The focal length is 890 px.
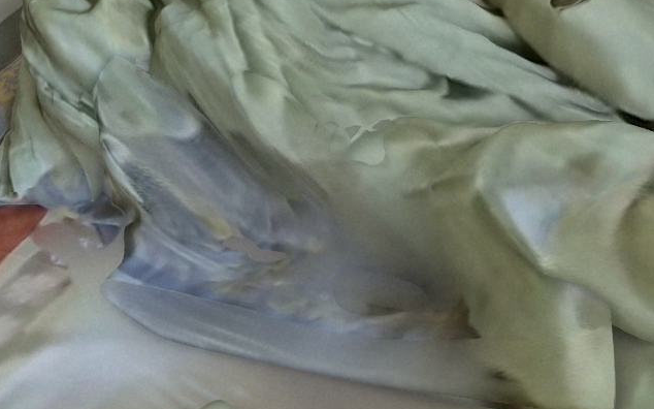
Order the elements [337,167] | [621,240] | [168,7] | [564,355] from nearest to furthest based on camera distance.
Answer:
[621,240] → [564,355] → [337,167] → [168,7]

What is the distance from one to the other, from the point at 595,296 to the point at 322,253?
0.850 ft

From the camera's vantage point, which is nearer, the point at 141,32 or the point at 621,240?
the point at 621,240

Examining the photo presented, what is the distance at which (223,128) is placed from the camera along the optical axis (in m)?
0.780

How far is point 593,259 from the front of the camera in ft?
1.984

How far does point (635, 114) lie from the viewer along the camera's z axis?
73.2cm

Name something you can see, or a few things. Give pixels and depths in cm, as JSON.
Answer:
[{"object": "cloth", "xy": [535, 337], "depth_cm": 63.5}]

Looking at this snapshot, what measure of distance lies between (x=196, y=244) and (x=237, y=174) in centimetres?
7.6

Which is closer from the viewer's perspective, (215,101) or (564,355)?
(564,355)

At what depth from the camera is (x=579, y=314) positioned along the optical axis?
0.633 metres

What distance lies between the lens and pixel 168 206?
831 mm

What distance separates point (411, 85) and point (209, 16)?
0.588 ft

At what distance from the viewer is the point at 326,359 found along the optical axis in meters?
0.692

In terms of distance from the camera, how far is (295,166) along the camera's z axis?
2.405 feet

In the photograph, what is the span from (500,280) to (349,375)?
13.5cm

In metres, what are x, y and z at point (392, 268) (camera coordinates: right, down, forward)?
(0.057, 0.055, 0.778)

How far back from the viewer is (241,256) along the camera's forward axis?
0.819 metres

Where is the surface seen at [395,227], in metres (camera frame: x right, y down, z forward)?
(0.055, 0.019, 0.717)
